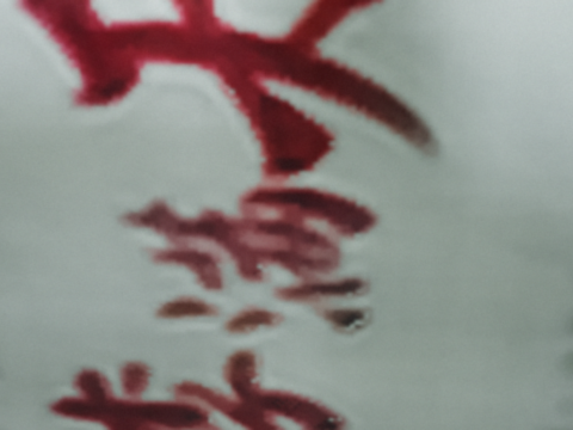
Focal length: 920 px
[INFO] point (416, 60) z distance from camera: 7.0 cm.
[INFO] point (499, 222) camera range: 7.7 cm.
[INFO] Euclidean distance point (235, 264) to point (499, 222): 2.3 cm.
